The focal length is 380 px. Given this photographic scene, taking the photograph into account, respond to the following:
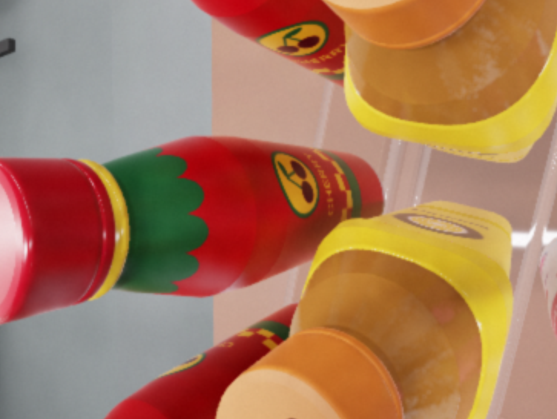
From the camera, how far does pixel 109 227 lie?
8.9 centimetres

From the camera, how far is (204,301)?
151.4 cm

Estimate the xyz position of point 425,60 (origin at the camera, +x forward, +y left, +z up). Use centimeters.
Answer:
(7.6, -3.1, 3.2)

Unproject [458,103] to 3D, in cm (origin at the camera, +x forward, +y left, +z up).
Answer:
(8.5, -4.3, 2.5)

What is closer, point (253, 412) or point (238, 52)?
point (253, 412)

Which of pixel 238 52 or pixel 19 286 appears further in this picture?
pixel 238 52

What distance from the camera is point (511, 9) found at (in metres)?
0.070

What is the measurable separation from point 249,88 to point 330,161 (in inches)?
11.82

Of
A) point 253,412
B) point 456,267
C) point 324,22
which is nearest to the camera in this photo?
point 253,412

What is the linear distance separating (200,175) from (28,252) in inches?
1.81

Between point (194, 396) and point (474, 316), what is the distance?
0.111 m

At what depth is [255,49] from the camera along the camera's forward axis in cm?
43.6

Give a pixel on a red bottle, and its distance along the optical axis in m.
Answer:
(223, 240), 0.113 m

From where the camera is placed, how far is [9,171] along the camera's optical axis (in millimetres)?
80

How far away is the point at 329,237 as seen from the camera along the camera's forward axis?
0.414ft

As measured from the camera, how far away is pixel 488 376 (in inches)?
3.91

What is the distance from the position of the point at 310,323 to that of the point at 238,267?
0.110ft

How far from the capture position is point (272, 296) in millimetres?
449
